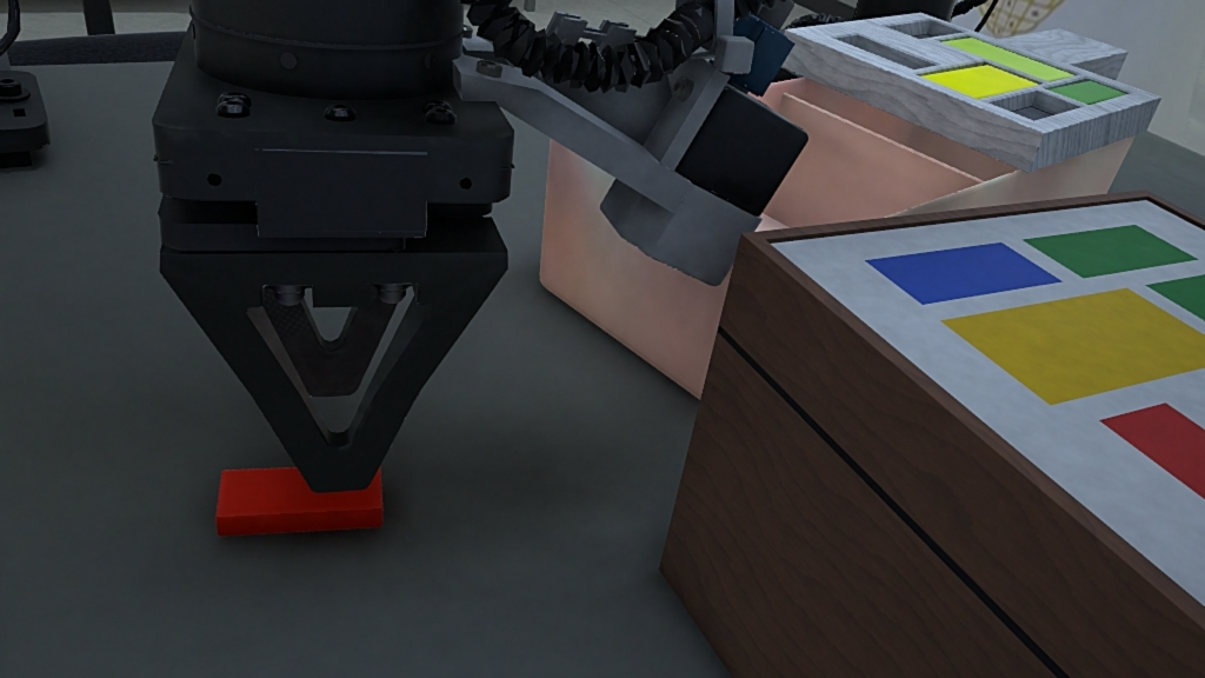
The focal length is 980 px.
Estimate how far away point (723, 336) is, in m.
0.229
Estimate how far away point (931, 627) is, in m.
0.181
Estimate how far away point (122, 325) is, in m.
0.335
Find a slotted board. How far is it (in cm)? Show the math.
Position in the image: (865, 64)
Opposite edges: (813, 25), (1143, 132)
Size in the image = sqrt((1143 - 813)**2 + (132 - 25)**2) = 347 px
Actual size ~ 15.7 cm
Distance = focal length * actual size / size in the image = 980 * 15.7 / 347 = 44.3 cm
